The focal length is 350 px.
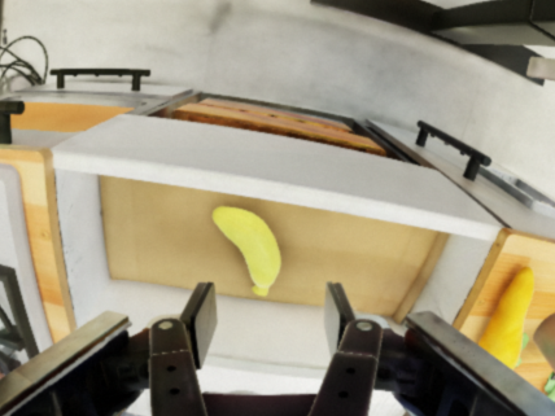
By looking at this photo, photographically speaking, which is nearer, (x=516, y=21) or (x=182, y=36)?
(x=516, y=21)

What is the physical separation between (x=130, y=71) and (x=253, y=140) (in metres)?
0.376

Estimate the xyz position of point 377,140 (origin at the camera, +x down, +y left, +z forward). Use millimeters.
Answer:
(-111, -163, 554)

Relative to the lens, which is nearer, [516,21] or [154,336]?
[154,336]

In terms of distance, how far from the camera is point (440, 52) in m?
0.682

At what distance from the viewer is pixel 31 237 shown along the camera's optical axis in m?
0.217

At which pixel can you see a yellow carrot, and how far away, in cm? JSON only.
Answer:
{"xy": [510, 310], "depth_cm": 22.1}

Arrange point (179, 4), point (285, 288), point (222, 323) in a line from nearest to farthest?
1. point (222, 323)
2. point (285, 288)
3. point (179, 4)

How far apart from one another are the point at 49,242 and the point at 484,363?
0.263 meters

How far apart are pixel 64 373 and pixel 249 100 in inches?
27.10

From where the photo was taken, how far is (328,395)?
6.7 centimetres

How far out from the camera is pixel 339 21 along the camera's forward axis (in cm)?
66.3

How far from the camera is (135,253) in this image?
1.077 ft

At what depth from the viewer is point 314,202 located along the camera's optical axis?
22.1cm

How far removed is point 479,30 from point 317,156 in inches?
17.12

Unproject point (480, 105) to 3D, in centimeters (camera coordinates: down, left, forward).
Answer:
(-25.3, -48.3, 72.7)

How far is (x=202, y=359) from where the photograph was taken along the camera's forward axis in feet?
0.397

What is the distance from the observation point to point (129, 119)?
315mm
